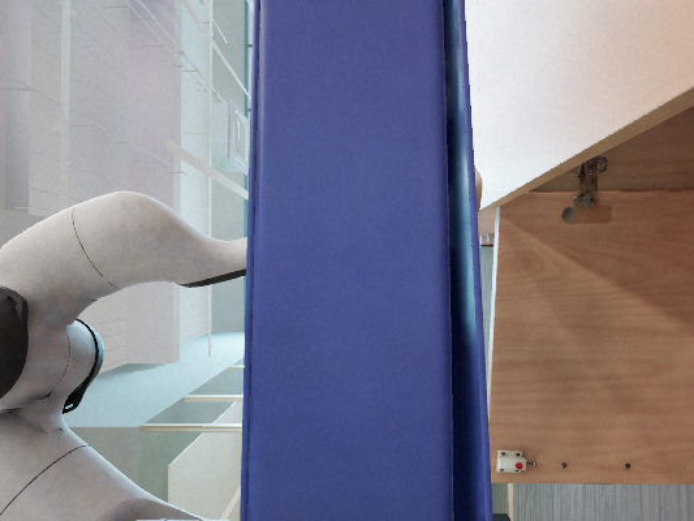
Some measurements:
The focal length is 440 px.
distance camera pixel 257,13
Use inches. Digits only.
2.8
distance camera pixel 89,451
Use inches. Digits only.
19.2
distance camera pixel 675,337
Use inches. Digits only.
24.6
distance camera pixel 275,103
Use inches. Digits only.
2.8
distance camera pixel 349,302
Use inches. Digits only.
2.8
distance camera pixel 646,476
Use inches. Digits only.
26.3
